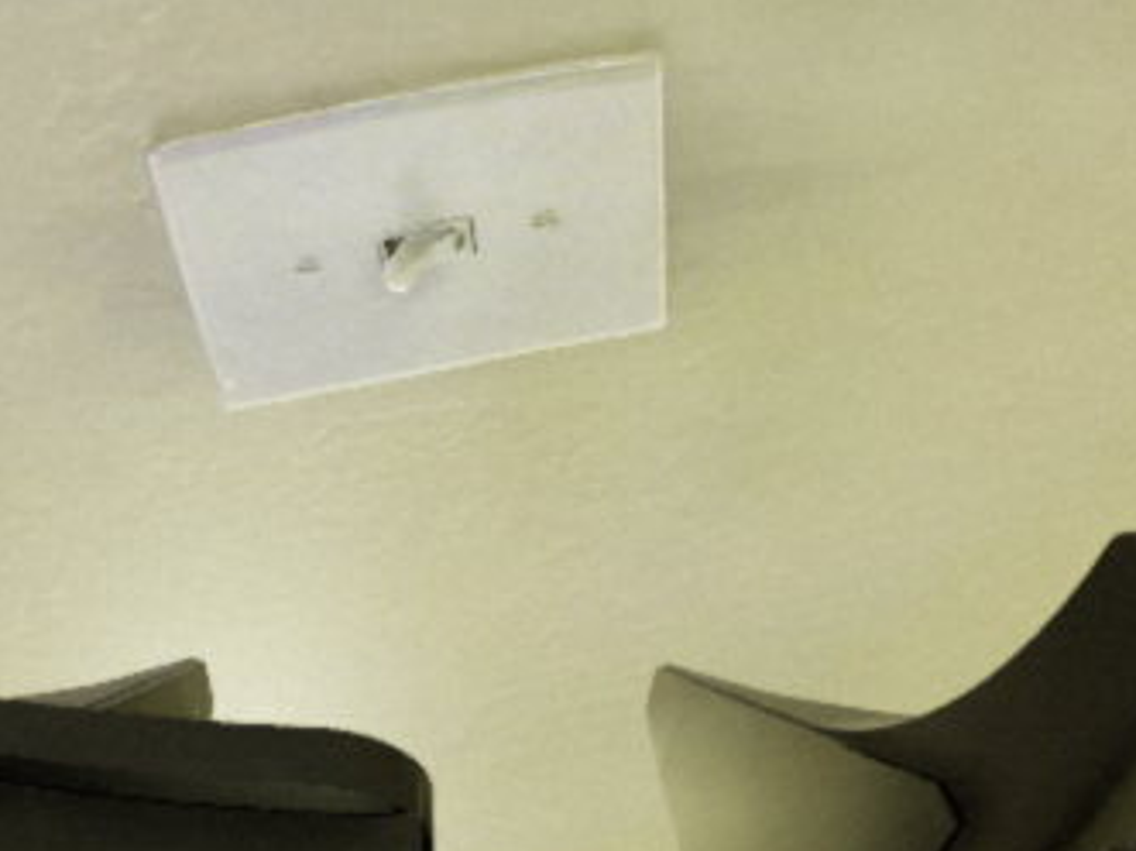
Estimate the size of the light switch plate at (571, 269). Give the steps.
Real size ≈ 12.2 cm
Opposite edges: (182, 277), (661, 185)
Apparent size = √((661 − 182)² + (277 − 185)²) = 488 px
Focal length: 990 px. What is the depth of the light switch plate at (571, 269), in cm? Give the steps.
Distance from the camera = focal length × real size / apparent size = 990 × 12.2 / 488 = 24.8 cm
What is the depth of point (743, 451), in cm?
31.3
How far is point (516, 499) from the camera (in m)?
0.306
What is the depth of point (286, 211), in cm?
23.4
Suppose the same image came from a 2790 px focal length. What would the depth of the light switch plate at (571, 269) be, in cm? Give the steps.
Distance from the camera = focal length × real size / apparent size = 2790 × 12.2 / 488 = 69.8 cm
